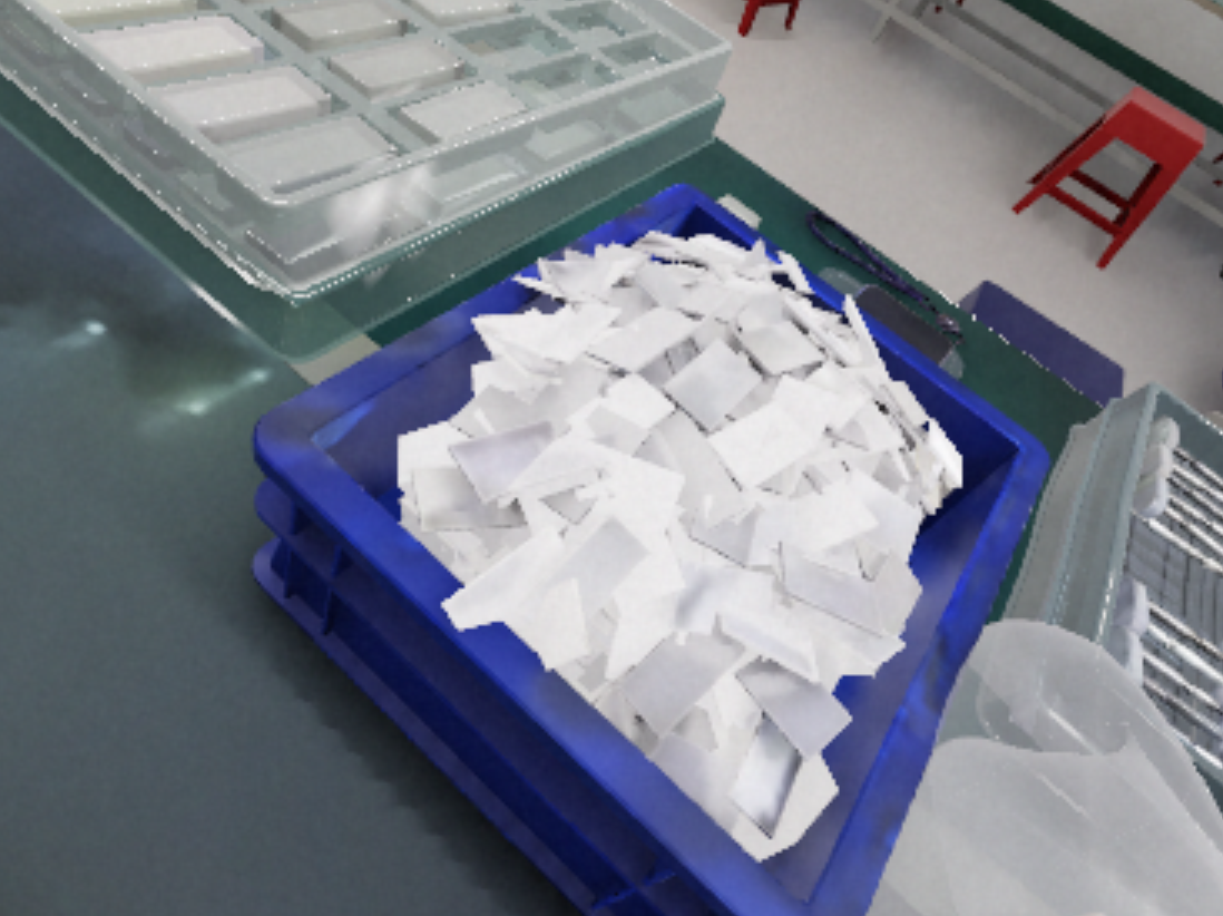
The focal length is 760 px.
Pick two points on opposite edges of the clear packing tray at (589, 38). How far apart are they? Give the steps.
True span ≈ 43.9 cm
Opposite edges: (7, 77), (718, 86)
Apparent span = sqrt((718 - 7)^2 + (86 - 77)^2) = 711 px
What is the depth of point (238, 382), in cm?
33.9
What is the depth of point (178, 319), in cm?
35.0
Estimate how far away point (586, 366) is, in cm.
25.2
